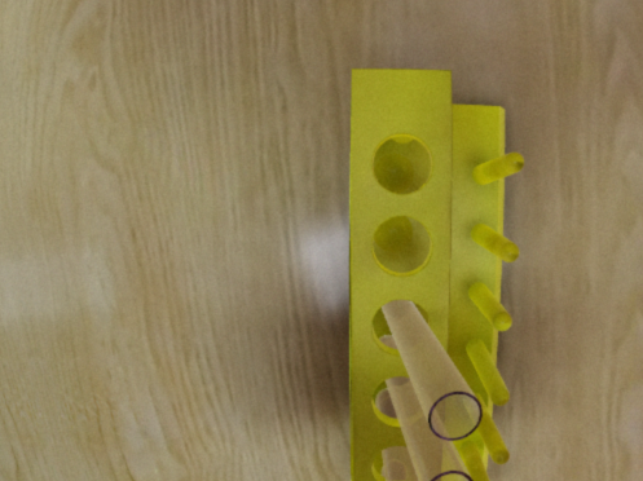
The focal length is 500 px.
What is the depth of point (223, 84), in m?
0.265
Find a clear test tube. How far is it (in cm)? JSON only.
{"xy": [430, 370], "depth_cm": 14.0}
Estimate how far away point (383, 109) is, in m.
0.183
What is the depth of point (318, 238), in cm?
27.7
